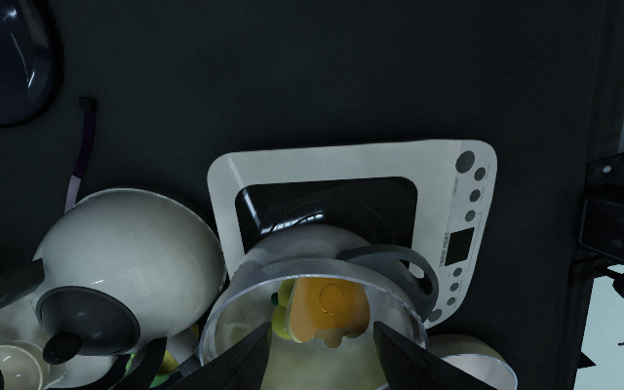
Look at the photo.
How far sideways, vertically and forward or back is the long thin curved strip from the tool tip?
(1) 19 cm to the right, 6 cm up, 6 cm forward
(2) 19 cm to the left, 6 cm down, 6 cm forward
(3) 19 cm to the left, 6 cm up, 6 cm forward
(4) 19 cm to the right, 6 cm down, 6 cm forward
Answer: (3)
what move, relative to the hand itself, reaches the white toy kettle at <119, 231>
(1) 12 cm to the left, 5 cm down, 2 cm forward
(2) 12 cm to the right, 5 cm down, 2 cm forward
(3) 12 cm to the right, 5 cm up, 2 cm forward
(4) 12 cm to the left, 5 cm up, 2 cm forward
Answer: (4)
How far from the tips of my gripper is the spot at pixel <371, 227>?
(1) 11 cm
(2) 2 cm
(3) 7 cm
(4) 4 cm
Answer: (3)
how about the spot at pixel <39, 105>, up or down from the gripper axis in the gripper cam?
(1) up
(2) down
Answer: (1)
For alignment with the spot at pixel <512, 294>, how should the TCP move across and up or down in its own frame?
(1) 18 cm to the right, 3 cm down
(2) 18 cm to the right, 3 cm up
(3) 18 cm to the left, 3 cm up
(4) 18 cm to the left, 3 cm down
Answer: (1)
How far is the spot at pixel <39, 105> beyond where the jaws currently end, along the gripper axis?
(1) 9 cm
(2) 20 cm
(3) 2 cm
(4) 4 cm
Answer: (4)
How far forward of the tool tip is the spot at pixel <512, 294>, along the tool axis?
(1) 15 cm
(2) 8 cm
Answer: (2)
